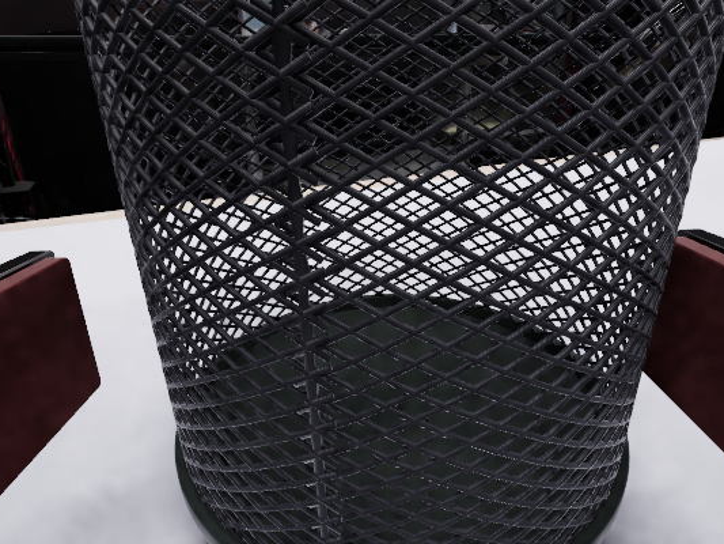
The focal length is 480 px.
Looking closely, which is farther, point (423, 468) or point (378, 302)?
point (378, 302)

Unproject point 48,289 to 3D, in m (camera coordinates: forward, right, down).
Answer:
(0.070, -0.045, 0.002)

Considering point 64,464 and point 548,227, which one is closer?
point 64,464

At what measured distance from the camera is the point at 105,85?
0.167 feet

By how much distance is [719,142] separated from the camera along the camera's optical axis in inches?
14.05

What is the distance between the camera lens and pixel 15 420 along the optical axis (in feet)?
0.207

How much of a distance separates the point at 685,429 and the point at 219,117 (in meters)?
0.102

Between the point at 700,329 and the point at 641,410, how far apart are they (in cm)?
4.1

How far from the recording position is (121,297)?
155 millimetres

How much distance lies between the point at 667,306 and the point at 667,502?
3.3 centimetres

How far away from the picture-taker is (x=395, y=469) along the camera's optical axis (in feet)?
0.267

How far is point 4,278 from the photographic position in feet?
0.217

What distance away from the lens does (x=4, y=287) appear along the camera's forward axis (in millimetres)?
63

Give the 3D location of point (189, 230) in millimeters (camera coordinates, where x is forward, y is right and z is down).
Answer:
(48, -17, -4)

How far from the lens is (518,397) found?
97mm

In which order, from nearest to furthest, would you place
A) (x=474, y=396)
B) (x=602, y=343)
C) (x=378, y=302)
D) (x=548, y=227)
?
(x=602, y=343), (x=474, y=396), (x=378, y=302), (x=548, y=227)
